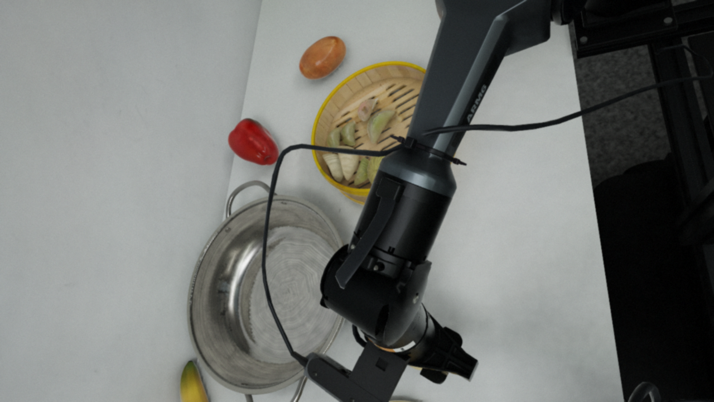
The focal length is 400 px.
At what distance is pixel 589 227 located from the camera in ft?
1.591

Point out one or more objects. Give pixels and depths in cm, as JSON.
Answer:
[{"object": "brown potato", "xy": [324, 65], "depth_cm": 71.1}, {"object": "yellow banana", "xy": [192, 381], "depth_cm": 62.1}, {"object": "red bell pepper", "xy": [242, 139], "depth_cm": 69.1}, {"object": "pale green dumpling", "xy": [373, 125], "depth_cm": 60.8}]

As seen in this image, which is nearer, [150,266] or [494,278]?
[494,278]

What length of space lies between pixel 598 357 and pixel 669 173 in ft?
2.291

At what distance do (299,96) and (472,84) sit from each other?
1.830ft

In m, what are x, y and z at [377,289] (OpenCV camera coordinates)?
(0.014, 0.059, 0.267)

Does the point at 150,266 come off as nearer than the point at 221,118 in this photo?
Yes

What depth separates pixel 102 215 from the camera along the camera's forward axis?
1.804 ft

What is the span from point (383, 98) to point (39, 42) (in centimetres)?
46.4

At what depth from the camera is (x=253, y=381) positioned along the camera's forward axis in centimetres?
56.1

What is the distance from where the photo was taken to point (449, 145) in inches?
10.58

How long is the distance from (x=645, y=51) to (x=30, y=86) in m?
1.550

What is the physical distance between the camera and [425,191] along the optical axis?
26.0 cm

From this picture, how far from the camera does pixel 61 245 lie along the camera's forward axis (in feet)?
1.639

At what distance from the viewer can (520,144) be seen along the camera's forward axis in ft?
1.820

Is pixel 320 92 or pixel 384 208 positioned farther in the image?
pixel 320 92

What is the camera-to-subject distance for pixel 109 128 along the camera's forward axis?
1.870ft

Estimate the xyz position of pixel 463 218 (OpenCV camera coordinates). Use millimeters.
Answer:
(148, 24, 554)
